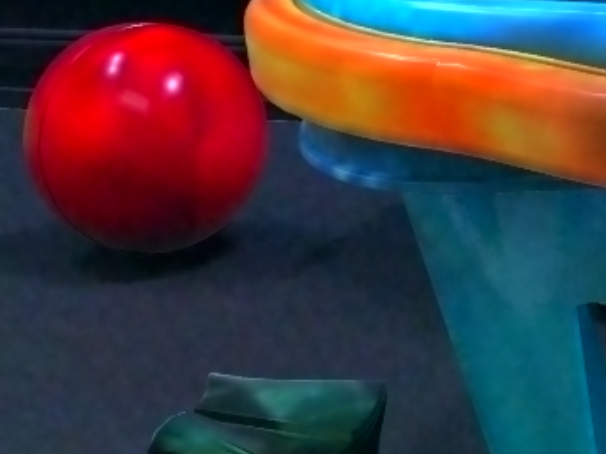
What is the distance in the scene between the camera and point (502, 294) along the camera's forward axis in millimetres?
479

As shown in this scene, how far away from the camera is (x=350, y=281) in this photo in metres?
0.785

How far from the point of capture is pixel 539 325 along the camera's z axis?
1.568 ft

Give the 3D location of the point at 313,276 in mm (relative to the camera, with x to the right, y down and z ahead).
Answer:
(2, 11, 792)

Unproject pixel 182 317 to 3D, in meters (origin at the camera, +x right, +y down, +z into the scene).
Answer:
(-0.027, 0.020, 0.769)

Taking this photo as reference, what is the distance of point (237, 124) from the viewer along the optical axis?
0.794 m

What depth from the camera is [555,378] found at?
481 millimetres

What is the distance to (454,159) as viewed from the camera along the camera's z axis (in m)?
0.462

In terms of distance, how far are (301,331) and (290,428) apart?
0.156m

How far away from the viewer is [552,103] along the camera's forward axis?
1.407 feet

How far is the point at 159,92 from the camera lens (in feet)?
2.578

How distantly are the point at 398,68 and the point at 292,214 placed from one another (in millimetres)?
395

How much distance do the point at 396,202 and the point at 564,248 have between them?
1.237 feet

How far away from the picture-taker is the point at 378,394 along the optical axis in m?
0.605

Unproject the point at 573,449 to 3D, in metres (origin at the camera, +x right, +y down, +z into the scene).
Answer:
(0.038, 0.032, 0.485)
